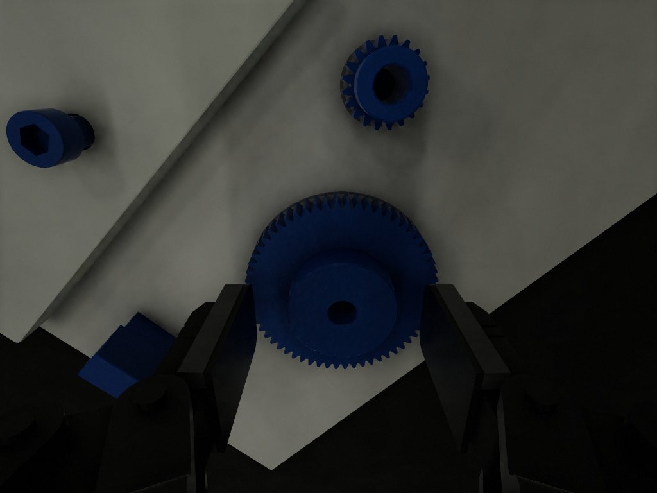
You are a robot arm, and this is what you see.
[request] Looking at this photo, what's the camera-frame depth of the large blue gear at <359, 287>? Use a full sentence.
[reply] The distance from the camera to the large blue gear at <359, 287> is 0.104 m.
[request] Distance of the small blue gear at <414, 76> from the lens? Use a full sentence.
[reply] Measured from the camera, the small blue gear at <414, 76> is 0.081 m away.
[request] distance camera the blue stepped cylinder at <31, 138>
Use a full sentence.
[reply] The camera sees the blue stepped cylinder at <31, 138> at a depth of 0.084 m.
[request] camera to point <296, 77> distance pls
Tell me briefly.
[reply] The camera is separated from point <296, 77> by 0.102 m.
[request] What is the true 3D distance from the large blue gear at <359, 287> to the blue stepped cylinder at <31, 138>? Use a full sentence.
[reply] Going straight from the large blue gear at <359, 287> to the blue stepped cylinder at <31, 138> covers 0.087 m.
